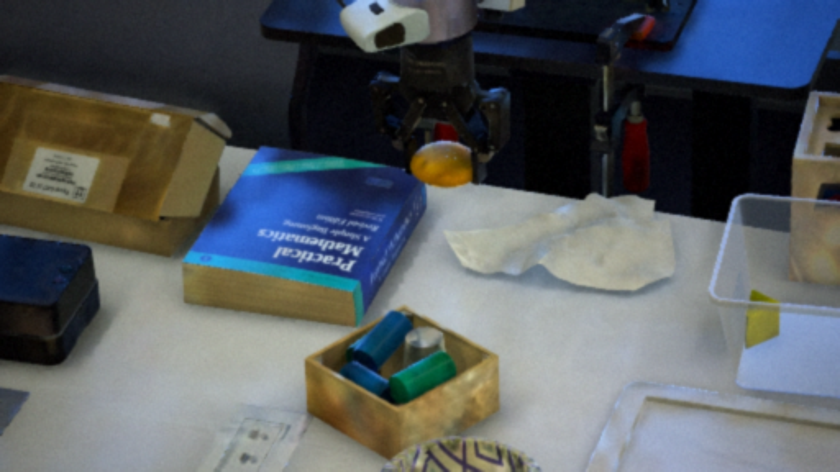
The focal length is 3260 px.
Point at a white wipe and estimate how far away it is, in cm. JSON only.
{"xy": [568, 241], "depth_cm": 331.4}
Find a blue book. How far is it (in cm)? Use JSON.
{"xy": [286, 230], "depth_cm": 330.4}
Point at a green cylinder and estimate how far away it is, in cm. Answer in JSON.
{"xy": [432, 367], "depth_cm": 302.8}
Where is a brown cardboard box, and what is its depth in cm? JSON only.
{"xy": [77, 190], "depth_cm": 337.0}
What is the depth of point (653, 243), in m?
3.327
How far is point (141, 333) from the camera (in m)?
3.236
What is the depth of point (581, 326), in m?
3.224
